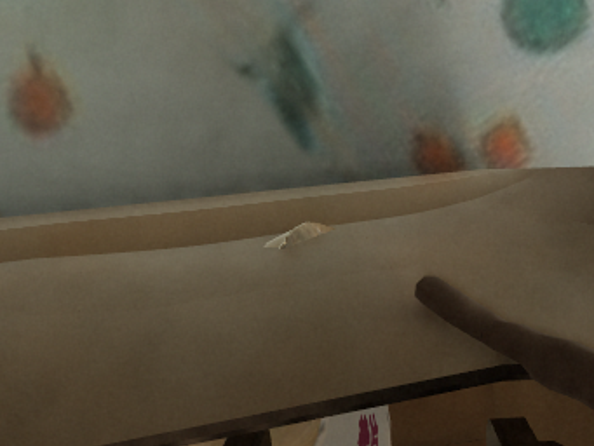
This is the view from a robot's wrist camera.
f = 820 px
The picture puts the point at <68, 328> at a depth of 9.9 cm.
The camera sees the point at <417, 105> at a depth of 30.5 cm.
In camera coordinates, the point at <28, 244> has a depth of 23.7 cm.
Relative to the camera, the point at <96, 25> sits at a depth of 29.3 cm.
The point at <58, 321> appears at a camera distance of 10.5 cm.
